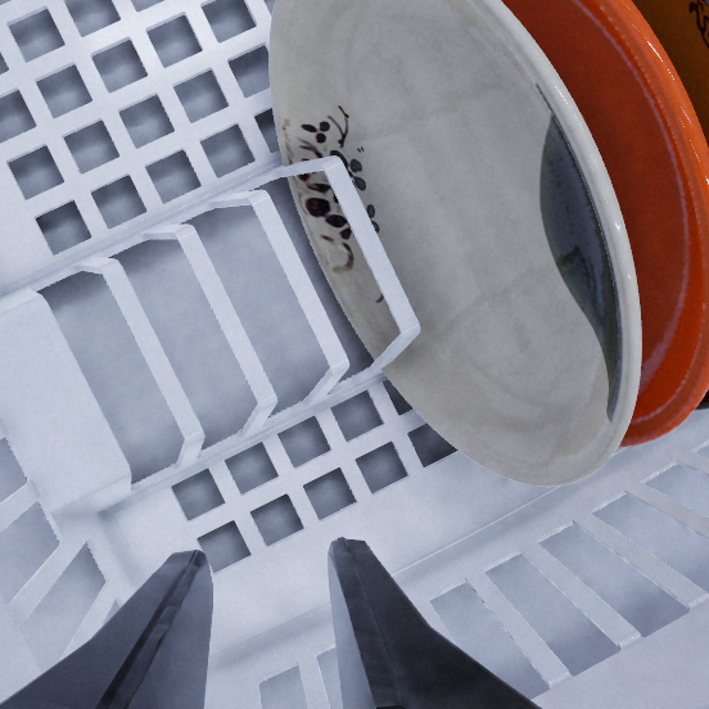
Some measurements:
[request] Give the depth of point (533, 192) relative to the camera.
[reply] 219 millimeters.
[request] Give the depth of point (152, 569) relative to the camera.
[reply] 314 millimeters.
[request] Give the depth of point (197, 121) relative to the camera.
[reply] 312 millimeters.
[request] Point (152, 569) sits on which side of the fingers, left or right?
[reply] Left.
[request] Is the gripper's aim off point (533, 192) by no more than 35 millimeters?
[reply] No.
